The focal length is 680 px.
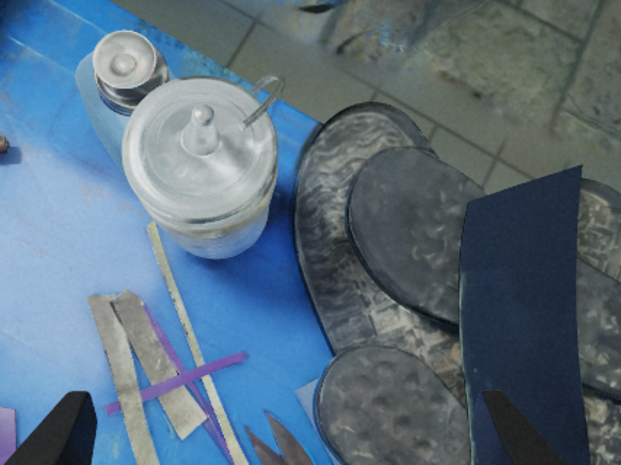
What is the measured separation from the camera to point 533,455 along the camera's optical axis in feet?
0.384

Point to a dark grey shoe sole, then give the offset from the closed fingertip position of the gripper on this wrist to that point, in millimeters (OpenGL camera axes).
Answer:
(405, 246), offset (61, 27, -271)

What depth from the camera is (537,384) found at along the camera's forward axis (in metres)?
0.402

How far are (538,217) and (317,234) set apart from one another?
13.7 cm

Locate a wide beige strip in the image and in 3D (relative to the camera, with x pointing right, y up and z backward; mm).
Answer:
(163,369), at (-85, -79, -390)

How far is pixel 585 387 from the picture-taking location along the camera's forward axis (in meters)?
0.412

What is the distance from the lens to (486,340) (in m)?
0.401

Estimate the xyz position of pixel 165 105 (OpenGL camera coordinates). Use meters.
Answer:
(-0.057, 0.050, -0.264)

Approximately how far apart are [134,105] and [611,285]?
0.305 m

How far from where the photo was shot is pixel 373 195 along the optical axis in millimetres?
410

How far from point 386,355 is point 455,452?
0.067 metres

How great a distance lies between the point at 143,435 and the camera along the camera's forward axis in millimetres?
380

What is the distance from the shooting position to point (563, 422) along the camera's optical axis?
0.400 meters

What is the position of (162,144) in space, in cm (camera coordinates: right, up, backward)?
(-5.6, 3.3, -25.5)

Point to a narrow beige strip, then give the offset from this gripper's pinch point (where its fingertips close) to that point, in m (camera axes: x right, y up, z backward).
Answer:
(154, 241), offset (-0.088, 0.029, -0.268)

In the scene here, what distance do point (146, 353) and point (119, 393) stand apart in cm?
2.6

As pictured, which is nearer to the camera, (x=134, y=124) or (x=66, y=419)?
(x=66, y=419)

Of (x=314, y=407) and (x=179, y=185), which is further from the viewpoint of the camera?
(x=314, y=407)

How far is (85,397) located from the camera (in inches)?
5.05

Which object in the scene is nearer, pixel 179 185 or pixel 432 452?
pixel 179 185
